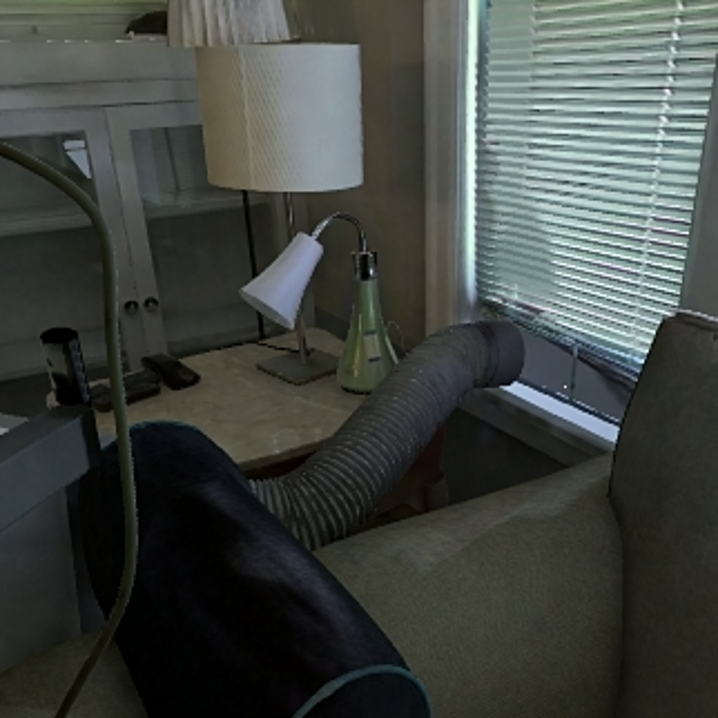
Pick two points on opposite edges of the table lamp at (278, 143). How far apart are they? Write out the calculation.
Physical size ≈ 28.7 cm
Edge pixels: (205, 146), (363, 141)
Size in pixels = √((363 − 205)² + (146 − 141)²) = 158 px
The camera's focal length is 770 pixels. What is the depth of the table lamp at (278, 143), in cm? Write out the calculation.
Distance = focal length × physical size / size in pixels = 770 × 28.7 / 158 = 139.9 cm
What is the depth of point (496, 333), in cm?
148.4
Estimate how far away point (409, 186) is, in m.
1.80
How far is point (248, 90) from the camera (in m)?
1.29
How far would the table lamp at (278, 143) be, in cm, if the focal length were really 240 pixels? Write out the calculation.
Distance = focal length × physical size / size in pixels = 240 × 28.7 / 158 = 43.6 cm
